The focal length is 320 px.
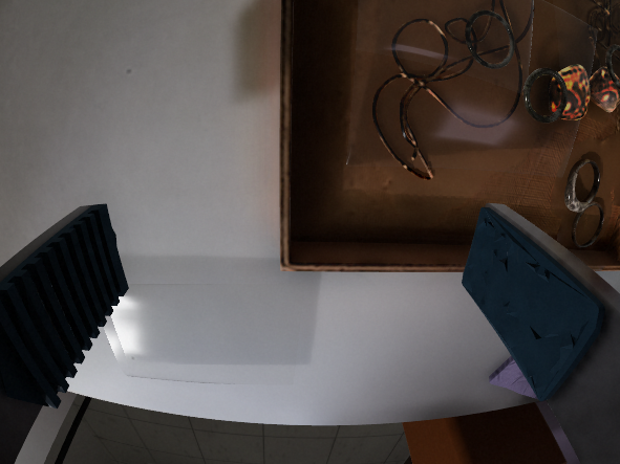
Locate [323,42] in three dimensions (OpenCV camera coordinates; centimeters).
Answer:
(0.4, -5.4, 8.1)

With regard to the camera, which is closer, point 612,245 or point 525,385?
point 612,245

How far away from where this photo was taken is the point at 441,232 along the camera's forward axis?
10.7cm

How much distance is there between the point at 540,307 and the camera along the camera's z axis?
48mm

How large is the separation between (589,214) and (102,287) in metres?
0.179

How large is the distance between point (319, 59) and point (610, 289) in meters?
0.087

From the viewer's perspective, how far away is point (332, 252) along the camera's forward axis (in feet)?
0.328

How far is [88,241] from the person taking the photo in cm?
5.7

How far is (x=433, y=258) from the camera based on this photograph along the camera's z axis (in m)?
0.100

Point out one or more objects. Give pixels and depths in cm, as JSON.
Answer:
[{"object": "small clear bag", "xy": [212, 332], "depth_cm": 11.4}, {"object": "silver ring", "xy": [583, 203], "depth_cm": 10.0}]

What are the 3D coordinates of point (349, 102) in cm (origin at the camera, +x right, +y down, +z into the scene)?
(1.2, -3.8, 8.8)

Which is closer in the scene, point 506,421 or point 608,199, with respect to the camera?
point 608,199

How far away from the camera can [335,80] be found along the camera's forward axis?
0.085 m

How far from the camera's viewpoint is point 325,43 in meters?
0.081

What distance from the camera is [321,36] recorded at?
0.080 metres

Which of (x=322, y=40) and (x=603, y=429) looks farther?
(x=322, y=40)

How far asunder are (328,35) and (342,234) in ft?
0.206

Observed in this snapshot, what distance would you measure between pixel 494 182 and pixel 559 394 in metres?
0.078
